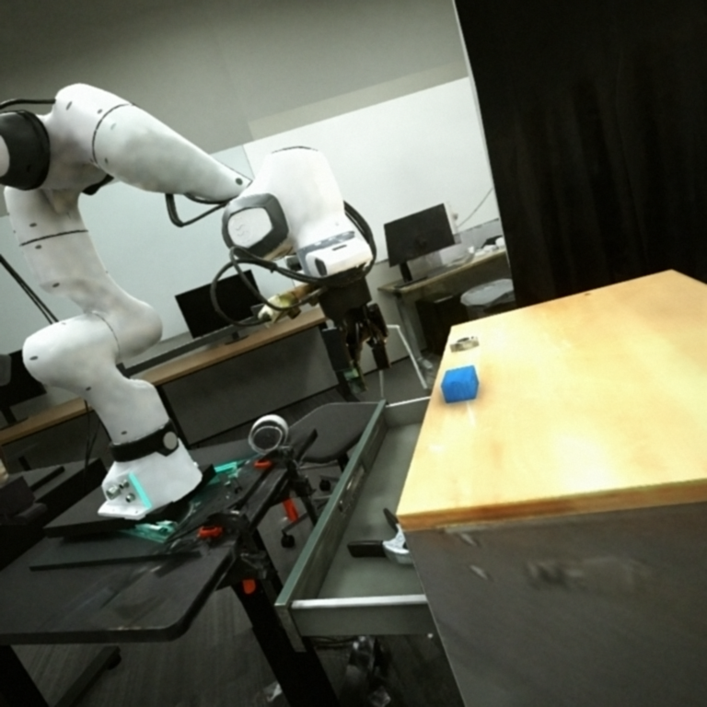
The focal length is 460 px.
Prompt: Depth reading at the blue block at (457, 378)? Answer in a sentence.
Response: The range from the camera to the blue block at (457, 378) is 67 centimetres.

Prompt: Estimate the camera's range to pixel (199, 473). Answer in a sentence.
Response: Seen from the camera, pixel (199, 473) lies at a depth of 95 centimetres.

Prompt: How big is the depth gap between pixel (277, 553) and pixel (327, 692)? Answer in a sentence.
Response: The front-to-back separation from pixel (327, 692) back to pixel (277, 553) is 94 centimetres.

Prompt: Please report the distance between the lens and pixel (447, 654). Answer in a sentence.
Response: The distance between the lens and pixel (447, 654) is 50 centimetres.

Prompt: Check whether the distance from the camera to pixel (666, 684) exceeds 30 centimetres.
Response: yes

